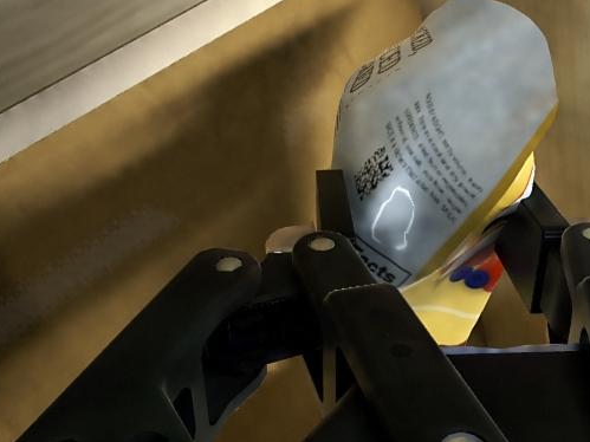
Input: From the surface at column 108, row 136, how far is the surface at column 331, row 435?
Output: ~15.7 cm
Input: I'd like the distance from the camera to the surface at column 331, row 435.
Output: Approximately 8.4 cm.
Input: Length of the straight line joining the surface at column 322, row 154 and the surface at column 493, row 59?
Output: Around 13.2 cm, point to point.
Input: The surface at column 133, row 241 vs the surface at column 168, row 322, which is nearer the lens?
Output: Pretty sure it's the surface at column 168, row 322.
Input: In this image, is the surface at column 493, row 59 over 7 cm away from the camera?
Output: Yes
